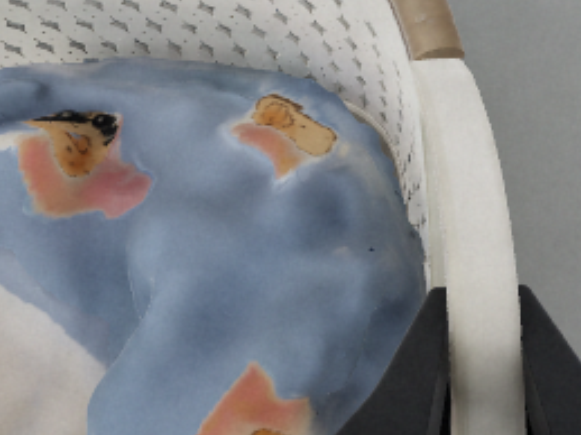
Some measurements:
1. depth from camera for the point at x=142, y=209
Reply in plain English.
The camera's distance to the point at x=142, y=209 comes out to 192 mm.
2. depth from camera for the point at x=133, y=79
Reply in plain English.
The camera's distance to the point at x=133, y=79 comes out to 224 mm.
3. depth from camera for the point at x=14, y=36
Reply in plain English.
The camera's distance to the point at x=14, y=36 comes out to 255 mm.
